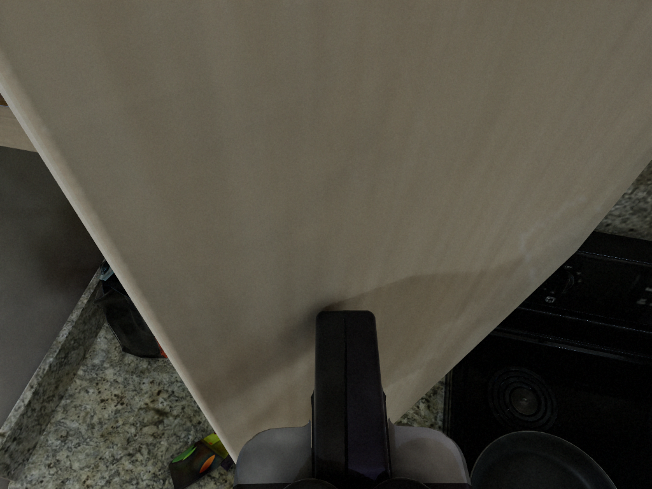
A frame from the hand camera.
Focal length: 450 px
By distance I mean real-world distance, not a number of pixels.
**Compute the norm of the vector from pixel (611, 430) to pixel (423, 55). Tell me briefly.**
I get 1093 millimeters.

**Compute the norm of the vector from pixel (323, 400) to pixel (230, 76). Tell me briefly.**
I get 56 millimeters.

**Compute the norm of the vector from pixel (502, 309) to pixel (13, 286). Tell me briefly.**
I get 810 millimeters.

**Is pixel (13, 286) out past 2000 millimeters from the camera? True or false?**
False.

**From where this photo was taken, how far away is pixel (511, 184)? Tell me briefly.**
It's roughly 137 millimeters from the lens.

